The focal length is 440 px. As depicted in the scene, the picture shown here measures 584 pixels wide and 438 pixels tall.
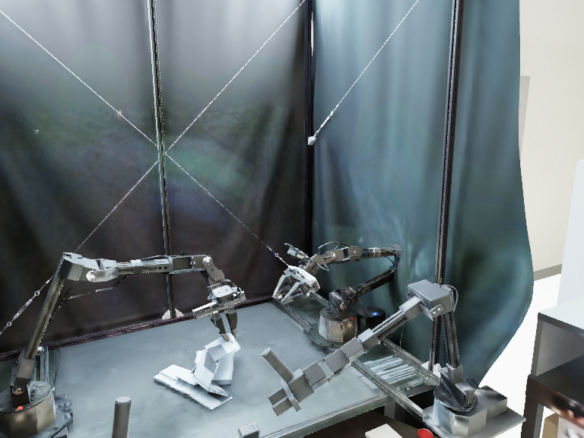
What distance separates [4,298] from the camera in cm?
139.5

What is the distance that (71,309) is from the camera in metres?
1.500

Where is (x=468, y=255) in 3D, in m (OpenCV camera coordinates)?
(0.489, 0.102, 1.205)

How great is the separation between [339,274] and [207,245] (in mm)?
536

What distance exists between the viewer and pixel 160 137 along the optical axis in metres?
1.515

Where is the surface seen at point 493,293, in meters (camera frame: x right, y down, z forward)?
(0.558, 0.205, 1.204)

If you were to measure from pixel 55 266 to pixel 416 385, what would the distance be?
120.9 cm

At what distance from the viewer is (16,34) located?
128.1 cm

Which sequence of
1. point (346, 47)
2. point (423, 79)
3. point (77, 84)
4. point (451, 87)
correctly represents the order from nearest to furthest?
point (451, 87) → point (423, 79) → point (77, 84) → point (346, 47)

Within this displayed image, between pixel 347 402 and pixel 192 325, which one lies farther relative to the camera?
pixel 192 325

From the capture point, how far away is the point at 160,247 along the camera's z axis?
1.610m

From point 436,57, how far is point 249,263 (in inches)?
41.19

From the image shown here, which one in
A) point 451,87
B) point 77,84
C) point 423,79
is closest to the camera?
point 451,87

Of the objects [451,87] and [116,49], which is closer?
[451,87]

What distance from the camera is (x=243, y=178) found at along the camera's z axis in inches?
67.61

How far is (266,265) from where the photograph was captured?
6.050 ft

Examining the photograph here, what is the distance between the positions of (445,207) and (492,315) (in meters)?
0.332

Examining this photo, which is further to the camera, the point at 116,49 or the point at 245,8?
the point at 245,8

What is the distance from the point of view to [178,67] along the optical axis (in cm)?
151.9

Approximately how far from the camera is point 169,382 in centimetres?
126.2

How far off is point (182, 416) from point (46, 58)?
3.680ft

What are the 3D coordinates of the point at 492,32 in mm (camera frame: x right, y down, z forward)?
(493, -460, 1072)

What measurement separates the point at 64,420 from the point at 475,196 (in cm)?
120.2
